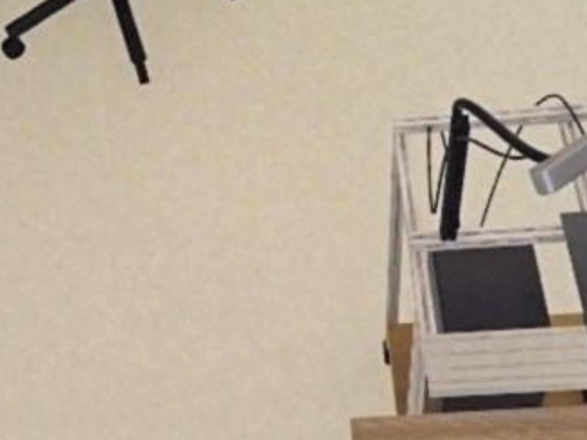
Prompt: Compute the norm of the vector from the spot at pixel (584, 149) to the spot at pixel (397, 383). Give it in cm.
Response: 95 cm

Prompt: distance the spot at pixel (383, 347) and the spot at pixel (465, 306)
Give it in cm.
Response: 50 cm

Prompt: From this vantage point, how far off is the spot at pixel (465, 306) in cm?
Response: 165 cm

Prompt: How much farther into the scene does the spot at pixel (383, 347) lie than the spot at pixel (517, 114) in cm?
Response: 58 cm

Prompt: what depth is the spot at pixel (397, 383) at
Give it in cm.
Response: 191 cm

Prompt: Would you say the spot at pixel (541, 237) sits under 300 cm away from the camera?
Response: Yes

